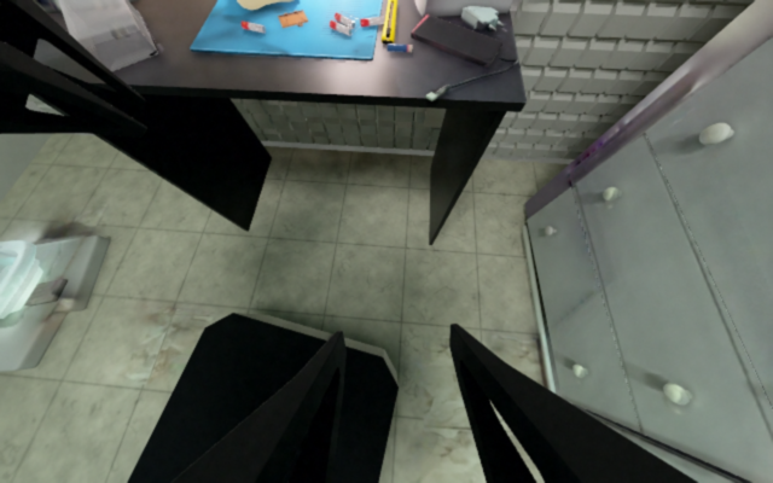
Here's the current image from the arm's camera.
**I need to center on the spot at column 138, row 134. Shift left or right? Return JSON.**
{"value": "left"}

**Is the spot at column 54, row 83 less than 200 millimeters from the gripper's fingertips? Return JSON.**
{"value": false}

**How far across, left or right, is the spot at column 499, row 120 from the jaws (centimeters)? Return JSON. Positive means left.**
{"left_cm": -19.9}

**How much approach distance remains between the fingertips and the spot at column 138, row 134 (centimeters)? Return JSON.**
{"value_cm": 16.0}

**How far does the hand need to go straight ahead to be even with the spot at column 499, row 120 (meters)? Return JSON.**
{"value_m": 0.360}

